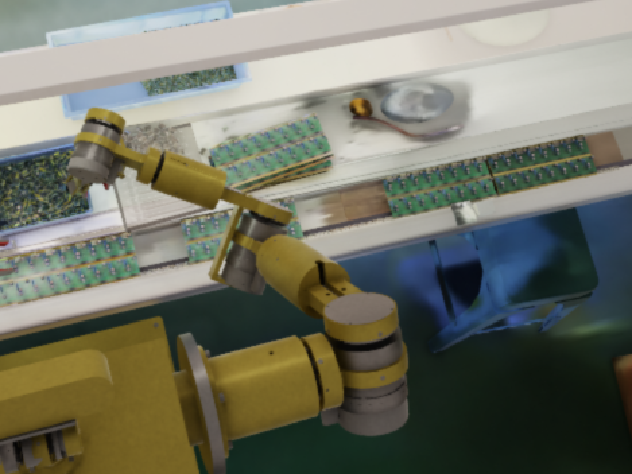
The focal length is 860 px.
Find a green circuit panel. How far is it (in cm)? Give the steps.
Position in the image: (96, 272)
Edge pixels: (13, 280), (136, 253)
Size in the image = sqrt((136 - 13)^2 + (280 - 253)^2) = 126 px
Physical size: about 24.3 cm
Distance from the camera = focal length * physical size / size in the image = 860 * 24.3 / 126 = 165.9 cm
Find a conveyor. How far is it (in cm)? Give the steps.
Position in the image: (629, 142)
Edge pixels: (454, 140), (474, 230)
Size in the image = sqrt((474 - 454)^2 + (230 - 140)^2) = 92 px
Physical size: about 20.1 cm
Distance from the camera = focal length * physical size / size in the image = 860 * 20.1 / 92 = 187.9 cm
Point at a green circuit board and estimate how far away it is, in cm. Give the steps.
Position in the image: (399, 189)
Edge pixels: (434, 167), (443, 208)
Size in the image = sqrt((443 - 434)^2 + (208 - 167)^2) = 42 px
Physical size: about 9.3 cm
Distance from the camera = focal length * physical size / size in the image = 860 * 9.3 / 42 = 190.4 cm
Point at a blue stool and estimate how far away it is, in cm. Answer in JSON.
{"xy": [510, 257], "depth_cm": 214.9}
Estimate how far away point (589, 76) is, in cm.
198.8
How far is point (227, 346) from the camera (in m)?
2.421
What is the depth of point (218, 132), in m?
1.822
